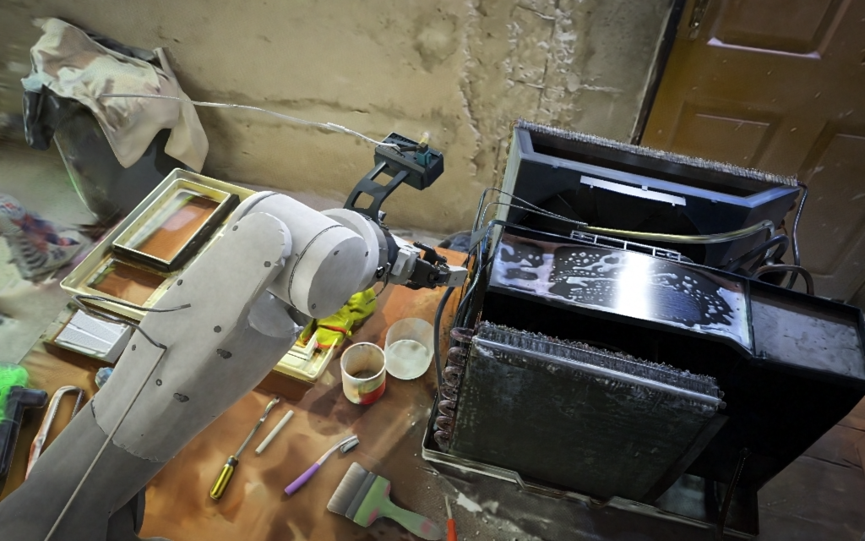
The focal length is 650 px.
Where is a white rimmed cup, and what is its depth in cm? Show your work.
Pixel: (356, 358)
Endpoints: (363, 342), (363, 403)
Size in pixels = 403 - 342 = 61 px
Physical size ~ 10.6 cm
Distance = focal length * physical size / size in pixels = 650 * 10.6 / 61 = 113.0 cm
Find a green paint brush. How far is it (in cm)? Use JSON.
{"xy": [357, 483], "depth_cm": 101.1}
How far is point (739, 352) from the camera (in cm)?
81.1
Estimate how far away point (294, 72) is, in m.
2.05
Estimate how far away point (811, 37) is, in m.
1.65
